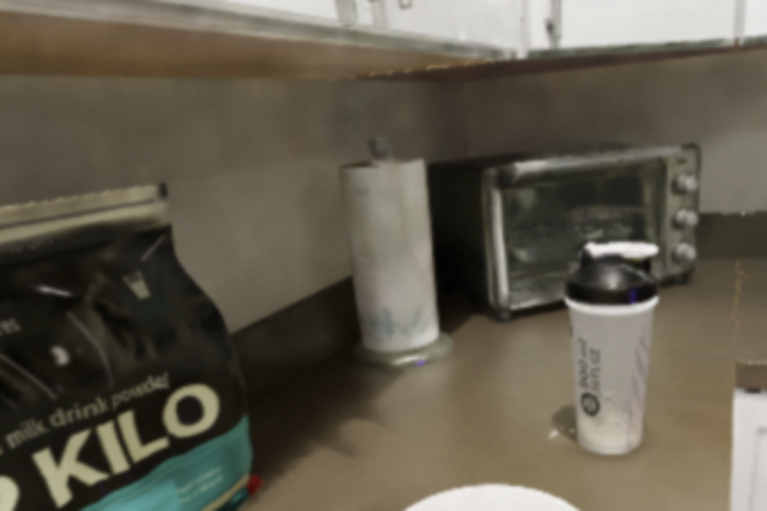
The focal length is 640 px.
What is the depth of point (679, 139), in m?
1.42
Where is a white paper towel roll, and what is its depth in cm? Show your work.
Position in the image: (410, 301)
Edge pixels: (381, 162), (399, 350)
Size in the image = √((399 − 381)² + (350 − 162)²) = 189 px
Actual size ≈ 28.1 cm
Distance = focal length × actual size / size in the image = 640 × 28.1 / 189 = 95.2 cm
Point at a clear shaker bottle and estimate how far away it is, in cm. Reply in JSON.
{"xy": [614, 335], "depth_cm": 64.1}
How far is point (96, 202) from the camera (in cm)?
54.4
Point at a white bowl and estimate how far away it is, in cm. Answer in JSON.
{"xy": [503, 500], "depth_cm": 53.3}
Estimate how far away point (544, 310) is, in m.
1.20
